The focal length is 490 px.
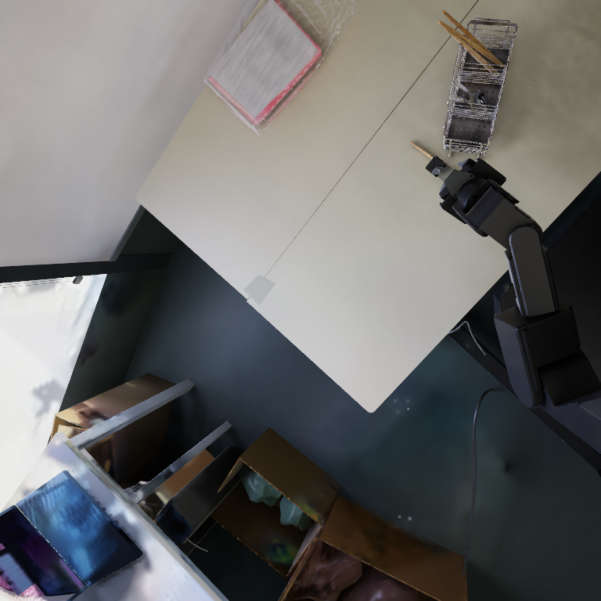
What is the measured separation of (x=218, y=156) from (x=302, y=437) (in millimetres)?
1262

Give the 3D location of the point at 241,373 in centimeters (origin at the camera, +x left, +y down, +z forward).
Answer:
(25.0, 31.0, 207.4)

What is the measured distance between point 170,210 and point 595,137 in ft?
3.079

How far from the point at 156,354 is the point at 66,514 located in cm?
83.6

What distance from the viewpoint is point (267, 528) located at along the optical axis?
1936 mm

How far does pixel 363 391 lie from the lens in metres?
1.126

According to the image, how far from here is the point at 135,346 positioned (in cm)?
220.3

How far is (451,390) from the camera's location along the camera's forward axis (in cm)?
182.3

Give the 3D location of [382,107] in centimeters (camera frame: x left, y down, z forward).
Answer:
(-17.4, -41.1, 104.4)

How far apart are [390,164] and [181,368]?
1.446 m

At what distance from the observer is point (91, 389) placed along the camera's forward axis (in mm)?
2030

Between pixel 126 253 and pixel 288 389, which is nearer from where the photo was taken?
pixel 126 253

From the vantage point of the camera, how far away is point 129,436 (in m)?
1.919

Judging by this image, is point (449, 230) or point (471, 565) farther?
point (471, 565)

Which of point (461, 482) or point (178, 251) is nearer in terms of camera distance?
point (461, 482)

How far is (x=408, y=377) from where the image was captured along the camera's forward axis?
186.5 centimetres

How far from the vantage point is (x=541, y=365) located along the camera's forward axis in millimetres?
796

